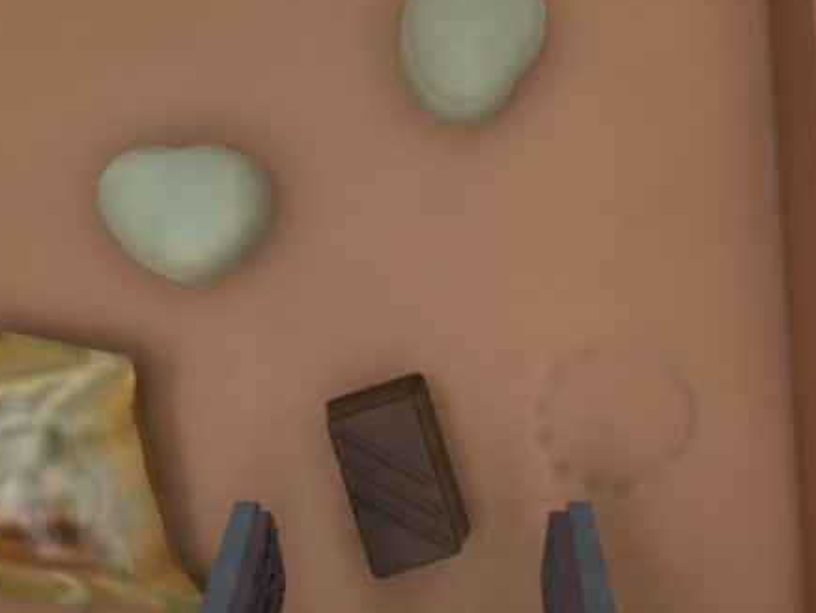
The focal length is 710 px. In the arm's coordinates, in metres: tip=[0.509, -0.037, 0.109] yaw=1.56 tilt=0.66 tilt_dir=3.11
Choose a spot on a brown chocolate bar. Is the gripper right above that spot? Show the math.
Brown chocolate bar: pixel (396, 492)
Where the gripper would land: (417, 503)
Offset right in the image: about -0.004 m
Offset up in the image: about 0.002 m
Image right, in the arm's axes = (cos(yaw), sin(yaw)) = (cos(1.56), sin(1.56)) = (0.011, 1.000)
Image up, in the arm's axes = (-sin(yaw), cos(yaw)) = (-1.000, 0.011)
Move = offset right * image right + offset up * image up = -0.004 * (0.011, 1.000) + 0.002 * (-1.000, 0.011) = (-0.002, -0.004) m
Goal = tip + move = (0.509, -0.037) + (-0.002, -0.004) = (0.507, -0.041) m
Length of the move = sqrt((-0.002)^2 + (-0.004)^2) = 0.004 m
Lined up (within 0.02 m)? 0.004 < 0.02, so yes
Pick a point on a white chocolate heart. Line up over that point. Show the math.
White chocolate heart: pixel (469, 66)
Where the gripper would land: (417, 503)
Offset right in the image: about 0.010 m
Offset up in the image: about 0.085 m
Image right, in the arm's axes = (cos(yaw), sin(yaw)) = (cos(1.56), sin(1.56)) = (0.011, 1.000)
Image up, in the arm's axes = (-sin(yaw), cos(yaw)) = (-1.000, 0.011)
Move = offset right * image right + offset up * image up = 0.010 * (0.011, 1.000) + 0.085 * (-1.000, 0.011) = (-0.085, 0.011) m
Goal = tip + move = (0.509, -0.037) + (-0.085, 0.011) = (0.424, -0.026) m
Length of the move = sqrt((-0.085)^2 + 0.011^2) = 0.086 m
Already lined up (within 0.02 m)? 0.086 >= 0.02, so no
